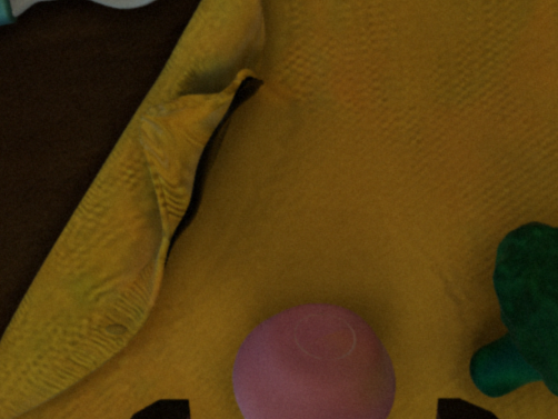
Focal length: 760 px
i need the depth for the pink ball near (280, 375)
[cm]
around 18.4 centimetres
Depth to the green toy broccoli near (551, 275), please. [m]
around 0.176 metres
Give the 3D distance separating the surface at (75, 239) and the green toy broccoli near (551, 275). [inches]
around 4.9 inches
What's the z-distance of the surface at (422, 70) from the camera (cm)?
around 20.5 centimetres
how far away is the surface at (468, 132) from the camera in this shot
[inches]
around 8.2 inches
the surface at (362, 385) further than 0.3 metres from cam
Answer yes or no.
no
